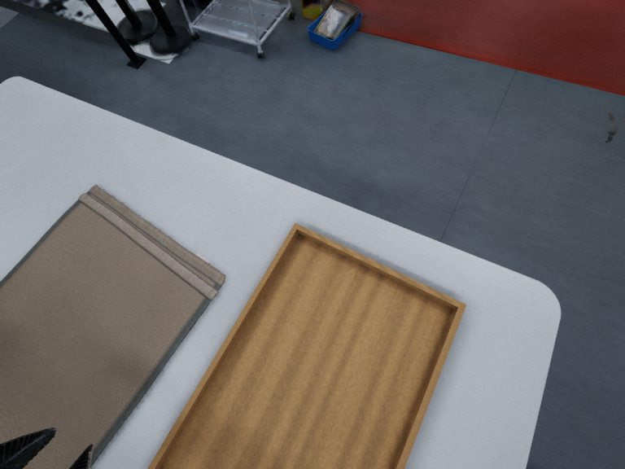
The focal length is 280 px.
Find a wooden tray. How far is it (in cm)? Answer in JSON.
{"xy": [286, 399], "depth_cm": 36.8}
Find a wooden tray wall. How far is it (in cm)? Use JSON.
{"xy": [264, 282], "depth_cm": 40.8}
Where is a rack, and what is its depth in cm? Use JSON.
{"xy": [253, 19], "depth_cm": 157.8}
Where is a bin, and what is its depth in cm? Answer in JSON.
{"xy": [329, 43], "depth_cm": 169.1}
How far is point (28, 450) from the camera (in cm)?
27.4
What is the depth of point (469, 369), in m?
0.365
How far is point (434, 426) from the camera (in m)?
0.348
